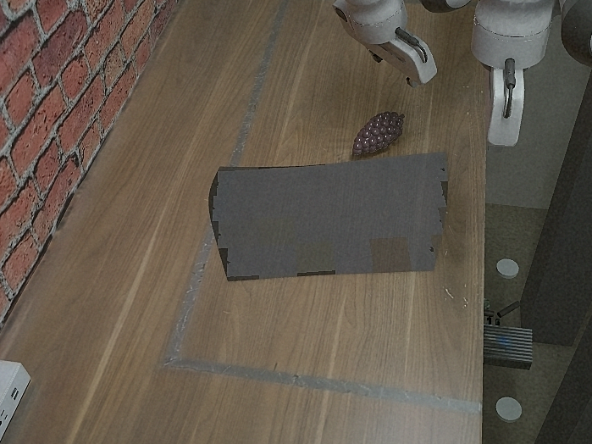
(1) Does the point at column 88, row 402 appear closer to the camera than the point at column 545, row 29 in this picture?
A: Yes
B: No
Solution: B
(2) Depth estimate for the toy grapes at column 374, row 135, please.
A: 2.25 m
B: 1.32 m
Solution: B
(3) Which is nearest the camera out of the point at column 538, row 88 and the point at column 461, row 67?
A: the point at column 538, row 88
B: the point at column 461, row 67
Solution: B
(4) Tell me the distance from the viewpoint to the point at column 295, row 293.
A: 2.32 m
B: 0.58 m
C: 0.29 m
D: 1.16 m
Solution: D
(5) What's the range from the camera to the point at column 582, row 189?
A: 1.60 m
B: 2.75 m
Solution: A
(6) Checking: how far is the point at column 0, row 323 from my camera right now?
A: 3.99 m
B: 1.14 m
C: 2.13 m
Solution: B
